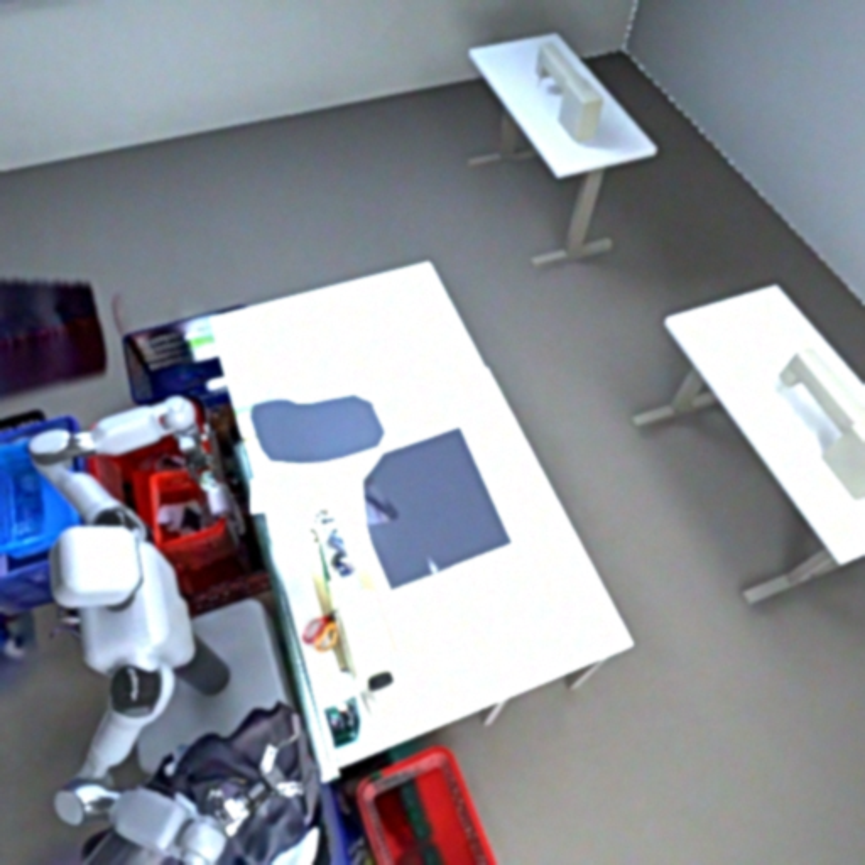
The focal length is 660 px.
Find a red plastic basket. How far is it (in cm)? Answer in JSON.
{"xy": [423, 811], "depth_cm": 240.8}
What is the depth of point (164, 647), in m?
1.598
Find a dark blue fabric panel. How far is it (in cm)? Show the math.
Location: (301, 429)
Endpoints: (255, 434), (383, 426)
Apparent size = √((383 - 255)² + (434 - 426)²) = 128 px
Real size ≈ 45.8 cm
Depth = focal length × real size / apparent size = 660 × 45.8 / 128 = 236.2 cm
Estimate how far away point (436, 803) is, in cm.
242.3
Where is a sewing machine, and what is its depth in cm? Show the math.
Location: (343, 566)
Endpoints: (316, 503), (374, 675)
Apparent size = √((374 - 316)² + (675 - 503)²) = 182 px
Real size ≈ 52.5 cm
Depth = focal length × real size / apparent size = 660 × 52.5 / 182 = 190.4 cm
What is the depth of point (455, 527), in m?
2.207
